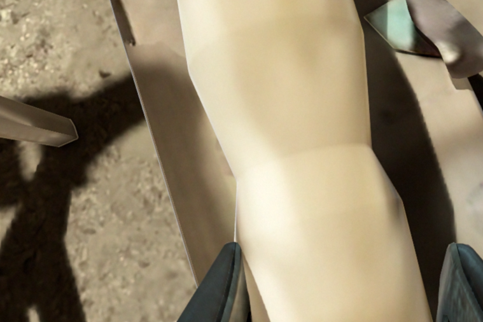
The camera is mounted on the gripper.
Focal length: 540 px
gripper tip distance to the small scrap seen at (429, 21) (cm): 12.5
